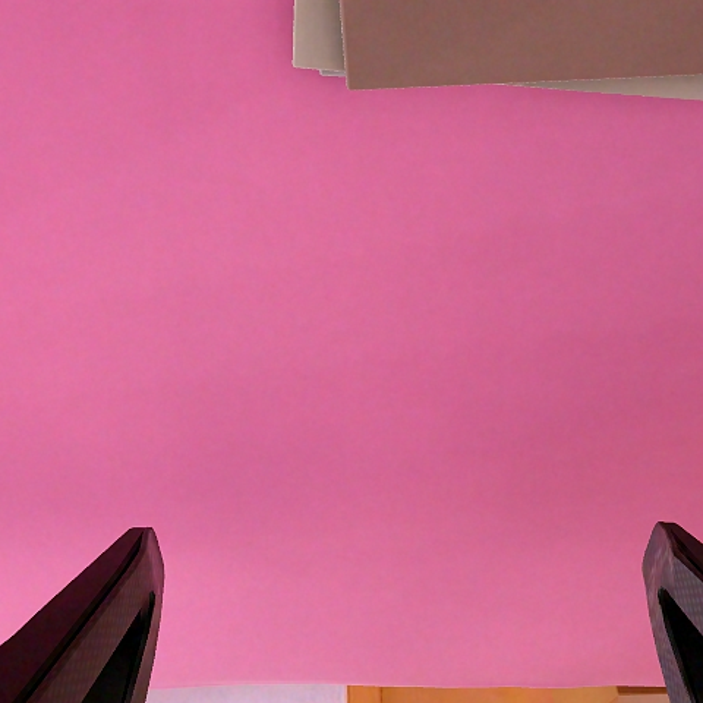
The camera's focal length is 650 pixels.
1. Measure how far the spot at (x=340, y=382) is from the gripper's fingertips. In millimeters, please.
394 mm.
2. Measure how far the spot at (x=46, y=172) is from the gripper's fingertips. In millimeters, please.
342 mm.
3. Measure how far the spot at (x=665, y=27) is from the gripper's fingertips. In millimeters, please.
256 mm.
